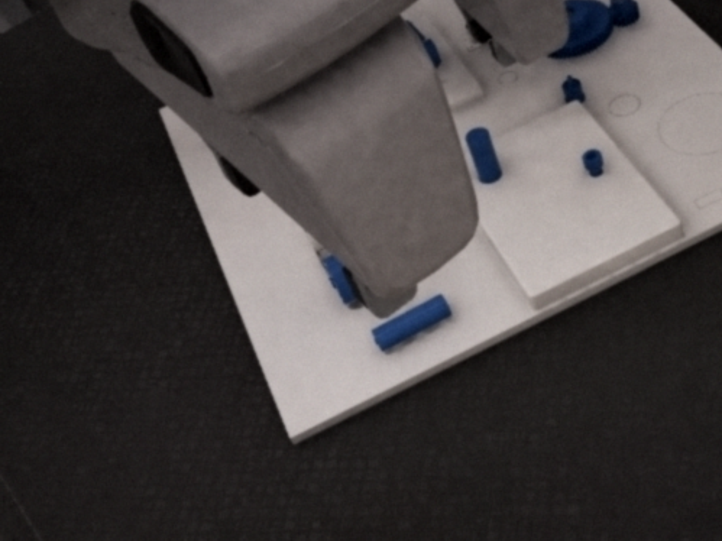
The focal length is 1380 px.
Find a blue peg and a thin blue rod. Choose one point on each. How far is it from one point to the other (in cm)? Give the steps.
Blue peg: pixel (475, 145), depth ≈ 90.1 cm
Thin blue rod: pixel (430, 311), depth ≈ 85.2 cm
Offset in the image plane ≈ 10.8 cm
Depth offset = 90.1 − 85.2 = 4.9 cm
Total distance = √(offset in the image plane² + depth offset²) = √(10.8² + 4.9²) = 11.9 cm
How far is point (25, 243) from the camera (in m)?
1.041
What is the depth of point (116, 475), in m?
0.850
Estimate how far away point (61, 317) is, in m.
0.970
